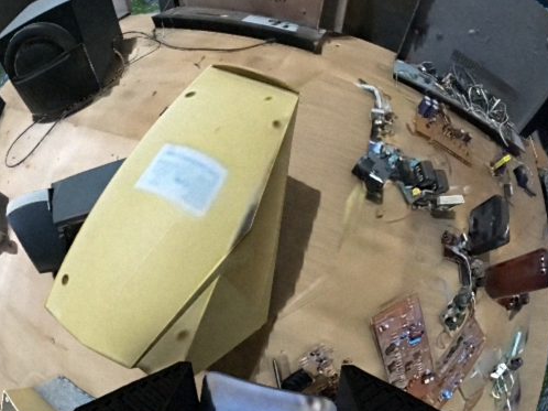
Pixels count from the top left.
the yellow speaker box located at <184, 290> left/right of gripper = left
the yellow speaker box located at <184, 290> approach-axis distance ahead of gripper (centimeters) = 6.3
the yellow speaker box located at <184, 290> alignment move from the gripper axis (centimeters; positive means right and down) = (-5.3, -1.6)
